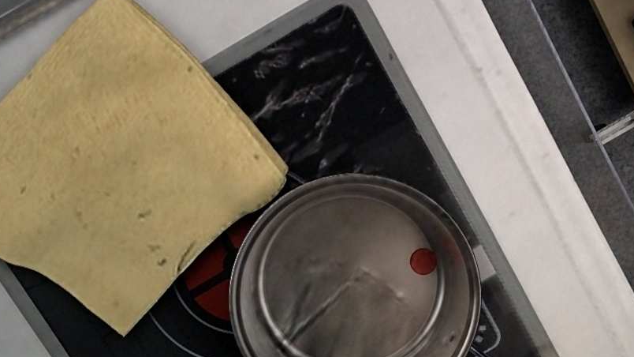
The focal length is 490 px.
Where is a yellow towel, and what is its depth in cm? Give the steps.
Position in the image: (83, 153)
Edge pixels: (17, 266), (209, 73)
Size in the image = √((209 − 17)² + (266 − 73)²) = 272 px
Actual size ≈ 11.2 cm
Distance = focal length × actual size / size in the image = 490 × 11.2 / 272 = 20.2 cm
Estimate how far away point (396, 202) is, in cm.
21.1
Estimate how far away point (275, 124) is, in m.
0.208
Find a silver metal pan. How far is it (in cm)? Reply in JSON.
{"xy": [356, 280], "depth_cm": 21.5}
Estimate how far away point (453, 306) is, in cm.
20.7
